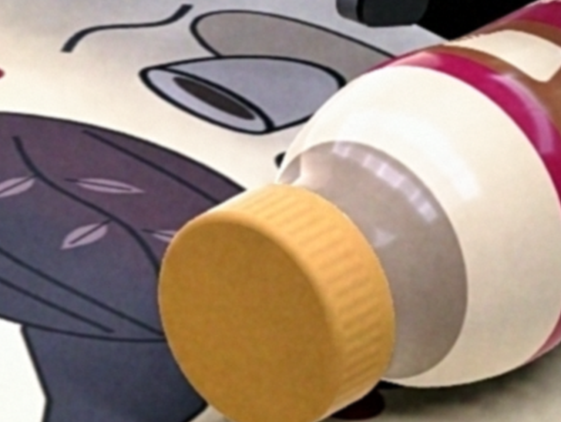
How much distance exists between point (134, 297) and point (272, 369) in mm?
75

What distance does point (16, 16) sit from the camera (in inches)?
30.48

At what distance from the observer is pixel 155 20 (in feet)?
2.54

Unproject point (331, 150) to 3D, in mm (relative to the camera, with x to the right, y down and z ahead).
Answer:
(9, -10, 608)

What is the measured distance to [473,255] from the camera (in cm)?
60.0

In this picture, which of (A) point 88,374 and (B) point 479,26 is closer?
(A) point 88,374

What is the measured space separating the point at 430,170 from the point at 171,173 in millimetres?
116

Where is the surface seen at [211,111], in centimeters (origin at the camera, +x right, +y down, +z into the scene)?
(-1.4, -2.0, 73.4)

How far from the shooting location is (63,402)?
0.62 m

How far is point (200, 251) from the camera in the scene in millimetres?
592

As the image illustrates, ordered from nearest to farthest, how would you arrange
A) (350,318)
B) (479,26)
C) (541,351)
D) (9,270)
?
(350,318)
(541,351)
(9,270)
(479,26)

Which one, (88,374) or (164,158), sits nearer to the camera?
(88,374)

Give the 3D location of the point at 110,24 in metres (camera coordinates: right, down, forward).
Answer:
(-0.037, -0.040, 0.772)

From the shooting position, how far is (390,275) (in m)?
0.59

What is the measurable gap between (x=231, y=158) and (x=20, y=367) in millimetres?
95

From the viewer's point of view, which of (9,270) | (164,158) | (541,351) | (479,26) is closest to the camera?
(541,351)

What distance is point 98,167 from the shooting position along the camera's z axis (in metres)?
0.71

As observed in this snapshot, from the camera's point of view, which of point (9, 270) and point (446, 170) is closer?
point (446, 170)

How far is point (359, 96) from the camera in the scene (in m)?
0.62

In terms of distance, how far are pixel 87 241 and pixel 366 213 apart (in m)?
0.10

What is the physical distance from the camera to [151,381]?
2.072ft

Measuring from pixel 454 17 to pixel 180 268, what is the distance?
20.9 cm

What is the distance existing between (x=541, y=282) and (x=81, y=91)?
16.2 cm
